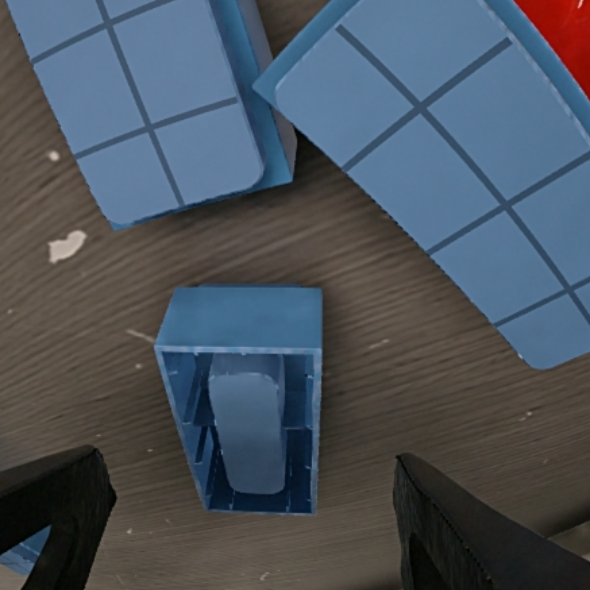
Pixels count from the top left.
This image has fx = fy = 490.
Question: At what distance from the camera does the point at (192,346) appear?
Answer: approx. 9.0 centimetres

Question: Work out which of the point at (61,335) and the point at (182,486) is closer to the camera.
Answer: the point at (61,335)

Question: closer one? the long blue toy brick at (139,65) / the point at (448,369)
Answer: the long blue toy brick at (139,65)

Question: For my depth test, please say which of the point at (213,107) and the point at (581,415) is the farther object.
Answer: the point at (581,415)

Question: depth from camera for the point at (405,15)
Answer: approx. 4.5 centimetres

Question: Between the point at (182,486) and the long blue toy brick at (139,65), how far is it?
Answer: approx. 14.7 centimetres

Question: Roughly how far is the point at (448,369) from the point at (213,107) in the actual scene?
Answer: approx. 9.2 centimetres

